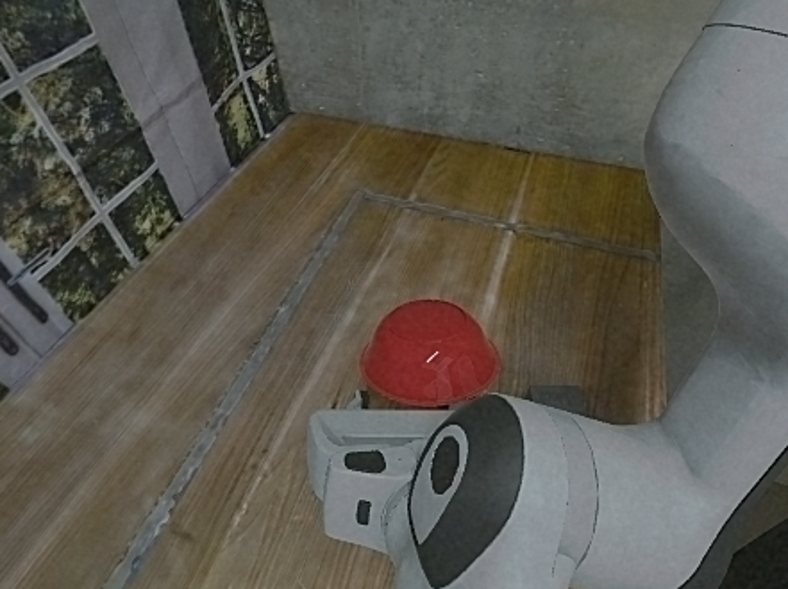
**9 cm wide hole, the red round dish pass or not
Answer yes or no.**
No

**Let me know the depth of the red round dish. Roughly is fine.**
51 cm

